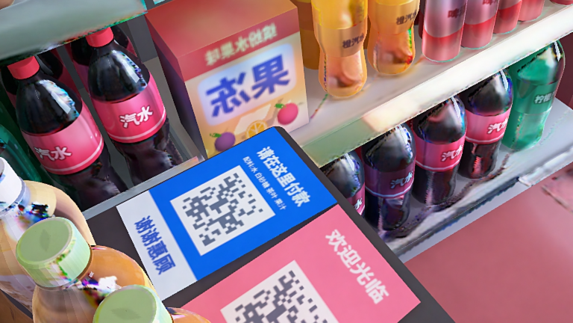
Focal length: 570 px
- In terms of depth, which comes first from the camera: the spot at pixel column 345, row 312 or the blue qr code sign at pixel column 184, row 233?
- The spot at pixel column 345, row 312.
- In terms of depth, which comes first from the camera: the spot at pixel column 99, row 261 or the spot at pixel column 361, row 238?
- The spot at pixel column 99, row 261.
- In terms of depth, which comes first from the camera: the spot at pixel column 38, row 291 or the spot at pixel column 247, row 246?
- The spot at pixel column 38, row 291.
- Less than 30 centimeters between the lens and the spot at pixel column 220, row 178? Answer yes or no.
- no
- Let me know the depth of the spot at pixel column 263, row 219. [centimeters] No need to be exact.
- About 54 centimeters.
